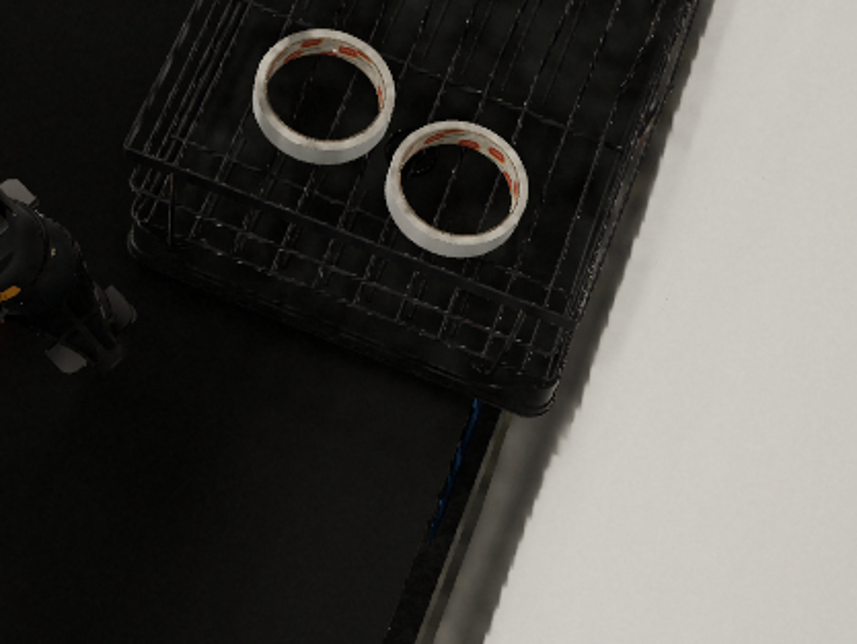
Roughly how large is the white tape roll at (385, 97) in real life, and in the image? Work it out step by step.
Real size ≈ 9.2 cm
Edge pixels: (253, 96), (394, 96)
Apparent size = 394 - 253 = 141 px
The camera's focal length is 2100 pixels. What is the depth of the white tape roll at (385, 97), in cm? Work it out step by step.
Depth = focal length · real size / apparent size = 2100 · 9.2 / 141 = 137.0 cm
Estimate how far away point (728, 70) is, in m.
1.226
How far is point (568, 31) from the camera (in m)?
1.461
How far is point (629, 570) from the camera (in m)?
0.811
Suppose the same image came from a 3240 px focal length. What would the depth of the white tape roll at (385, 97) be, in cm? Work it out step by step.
Depth = focal length · real size / apparent size = 3240 · 9.2 / 141 = 211.4 cm
